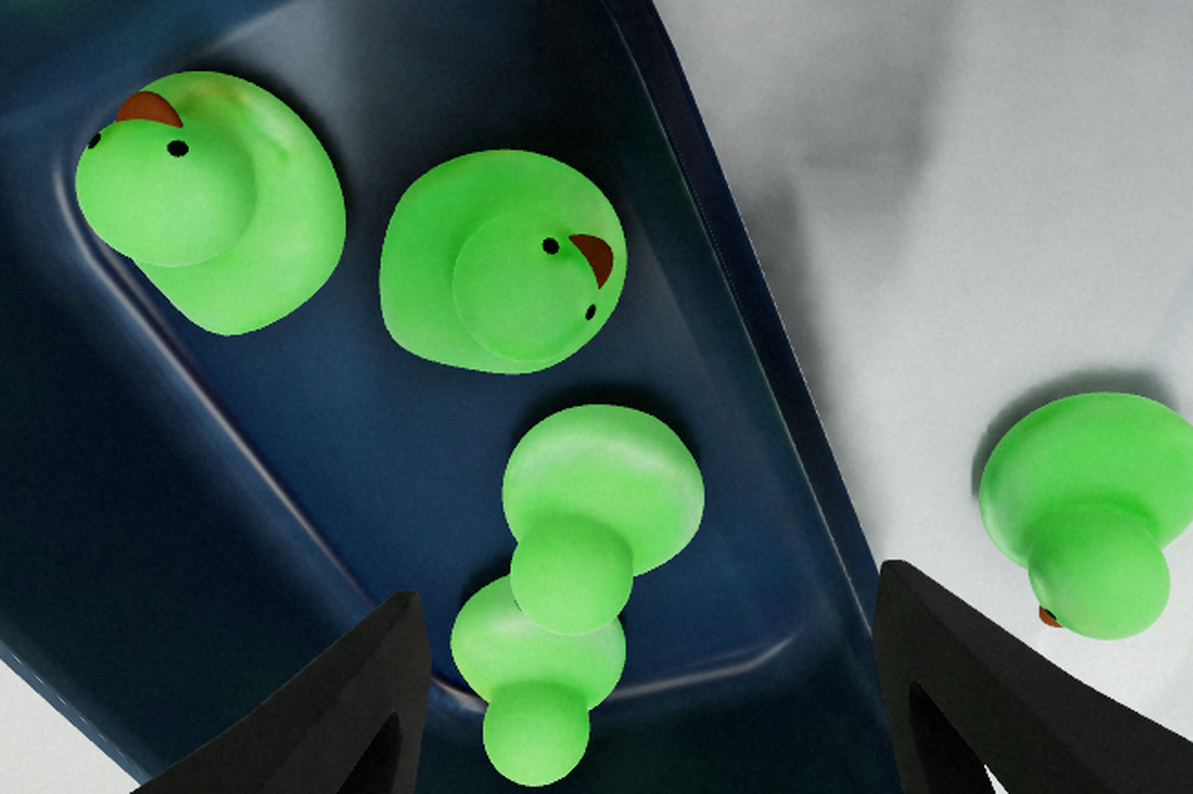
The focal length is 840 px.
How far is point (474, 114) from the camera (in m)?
0.172
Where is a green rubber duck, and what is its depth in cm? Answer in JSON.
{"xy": [1078, 458], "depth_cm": 18.5}
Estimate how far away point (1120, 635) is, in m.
0.179
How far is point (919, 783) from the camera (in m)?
0.095
